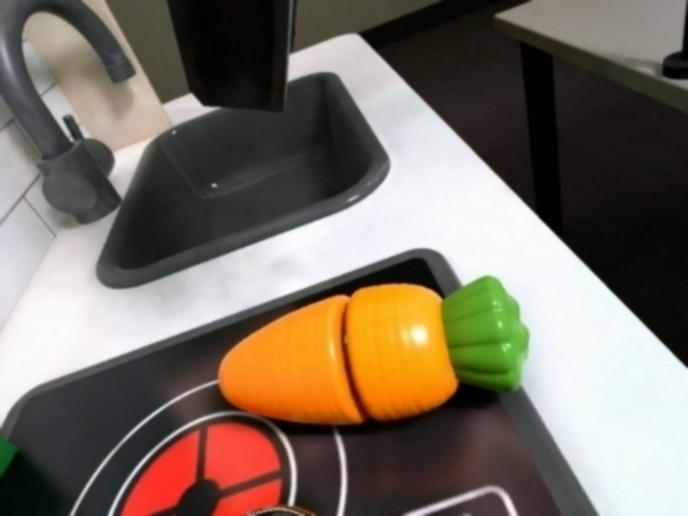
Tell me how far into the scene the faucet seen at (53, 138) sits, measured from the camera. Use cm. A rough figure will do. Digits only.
32
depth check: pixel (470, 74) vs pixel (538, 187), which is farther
pixel (470, 74)
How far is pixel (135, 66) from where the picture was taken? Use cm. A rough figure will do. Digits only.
43
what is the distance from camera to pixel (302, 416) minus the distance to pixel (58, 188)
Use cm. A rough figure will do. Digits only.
-19
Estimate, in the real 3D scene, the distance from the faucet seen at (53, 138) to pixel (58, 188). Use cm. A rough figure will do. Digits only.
3
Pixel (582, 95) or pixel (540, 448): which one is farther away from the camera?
pixel (582, 95)
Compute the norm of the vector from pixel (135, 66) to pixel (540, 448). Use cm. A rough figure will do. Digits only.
44
